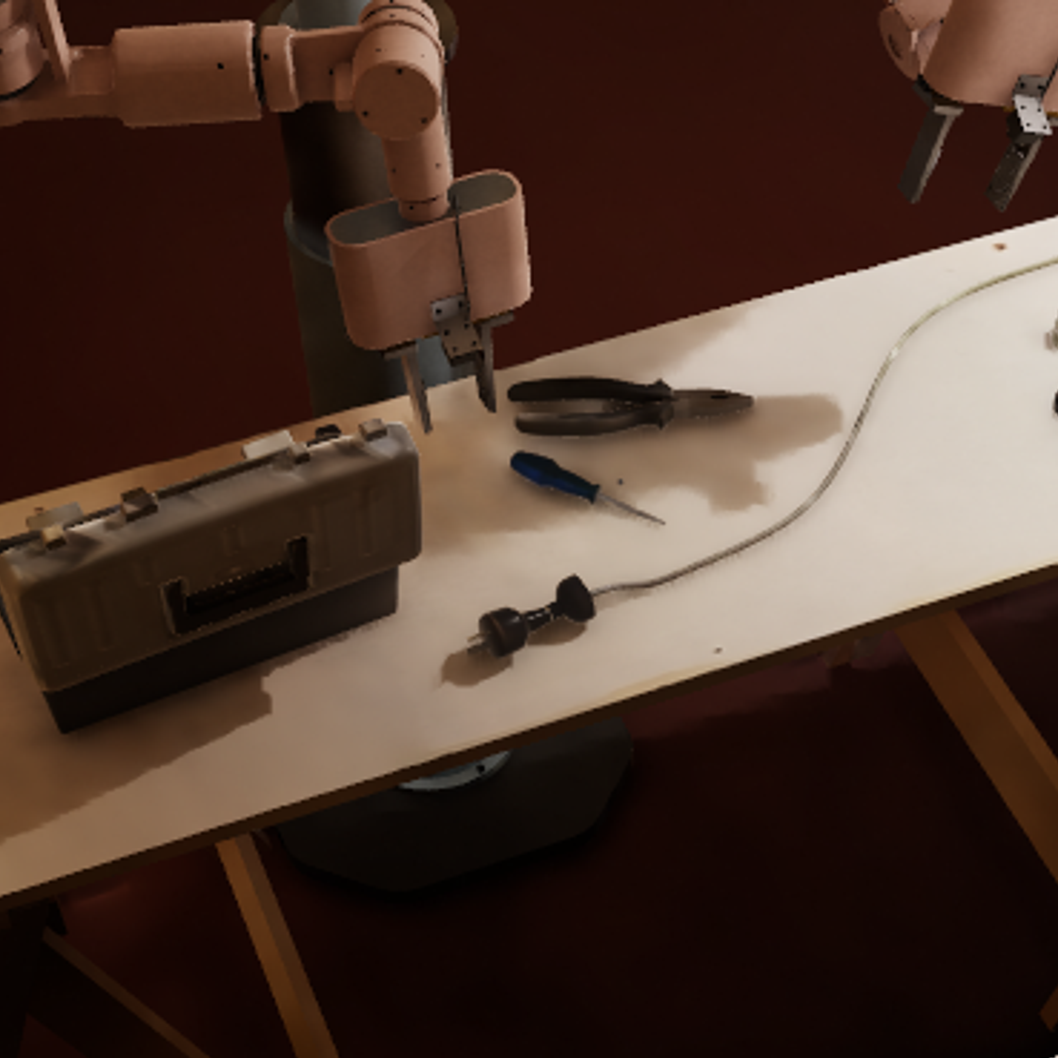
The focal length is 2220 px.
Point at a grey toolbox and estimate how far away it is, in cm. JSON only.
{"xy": [161, 620], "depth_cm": 162.4}
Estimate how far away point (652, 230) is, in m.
3.441
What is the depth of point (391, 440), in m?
1.608
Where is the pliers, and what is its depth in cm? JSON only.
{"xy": [658, 399], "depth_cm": 196.6}
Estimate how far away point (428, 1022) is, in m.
2.488
